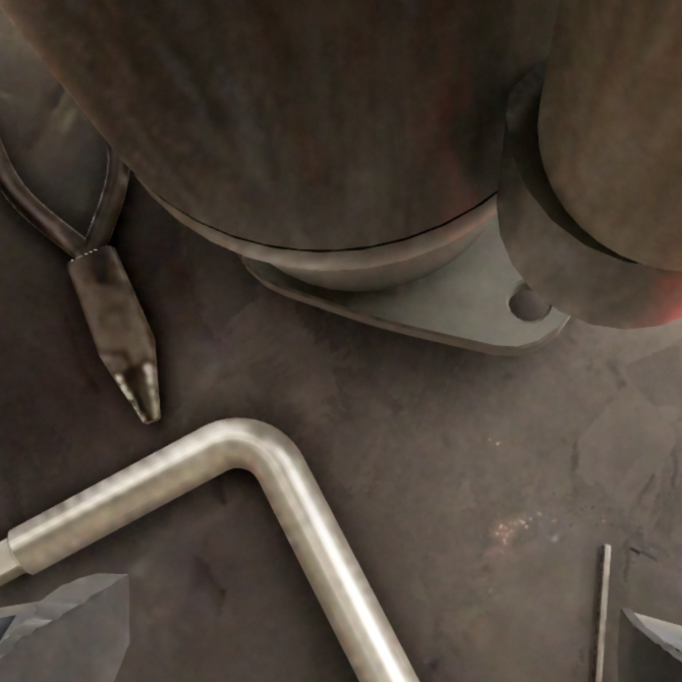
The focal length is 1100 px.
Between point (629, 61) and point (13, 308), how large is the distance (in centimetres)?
30.5

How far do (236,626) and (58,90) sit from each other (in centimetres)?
20.7

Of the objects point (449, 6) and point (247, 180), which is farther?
point (247, 180)

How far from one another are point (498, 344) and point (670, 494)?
8.2 cm

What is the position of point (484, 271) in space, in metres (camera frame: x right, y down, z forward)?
(0.046, -0.022, 0.351)

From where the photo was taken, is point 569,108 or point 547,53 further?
point 547,53

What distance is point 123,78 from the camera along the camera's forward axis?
18.1cm

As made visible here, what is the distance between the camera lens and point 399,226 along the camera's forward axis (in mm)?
247

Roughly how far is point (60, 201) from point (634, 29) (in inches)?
12.15

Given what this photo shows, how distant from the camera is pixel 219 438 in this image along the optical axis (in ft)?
1.198

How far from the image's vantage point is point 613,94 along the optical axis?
146mm

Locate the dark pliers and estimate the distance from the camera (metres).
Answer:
[112,325], 0.383 metres

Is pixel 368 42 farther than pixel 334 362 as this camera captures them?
No

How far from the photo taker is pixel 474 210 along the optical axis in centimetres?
25.9

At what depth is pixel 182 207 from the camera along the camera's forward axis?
257mm

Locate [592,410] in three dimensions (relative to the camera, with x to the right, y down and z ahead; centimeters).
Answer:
(8.6, 2.4, 37.4)

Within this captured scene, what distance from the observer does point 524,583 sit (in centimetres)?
36.4

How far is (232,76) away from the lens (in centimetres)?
16.9
